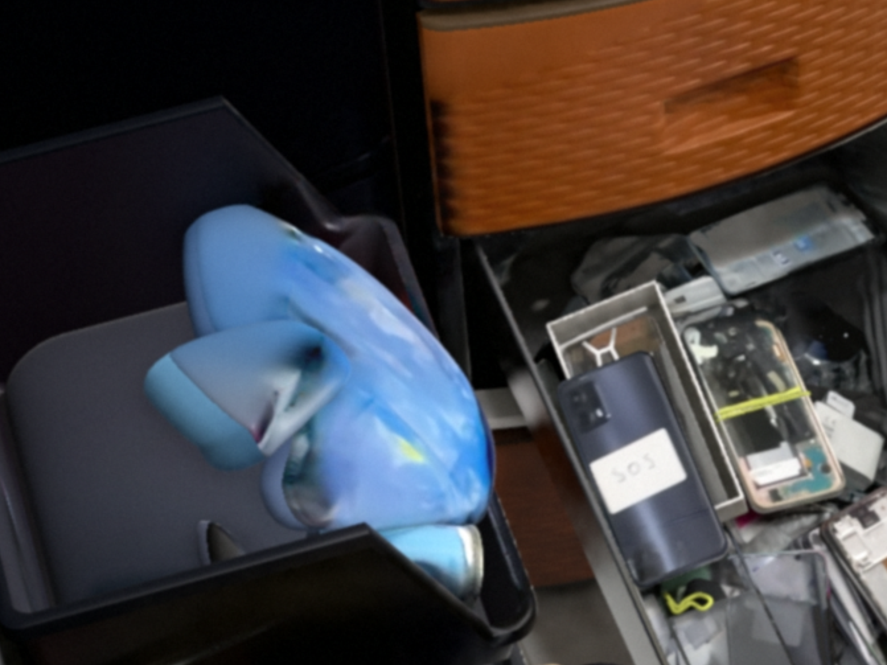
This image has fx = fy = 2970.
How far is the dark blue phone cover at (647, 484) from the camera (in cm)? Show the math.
Physical size ≈ 16.8 cm
Edges: (601, 366), (683, 572)
Size in the image = sqrt((683 - 601)^2 + (572 - 366)^2) = 222 px
Distance from the camera = focal length * physical size / size in the image = 2970 * 16.8 / 222 = 224.8 cm
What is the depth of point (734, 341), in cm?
230.6
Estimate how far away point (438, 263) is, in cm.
222.9
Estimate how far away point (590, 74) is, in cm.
204.5
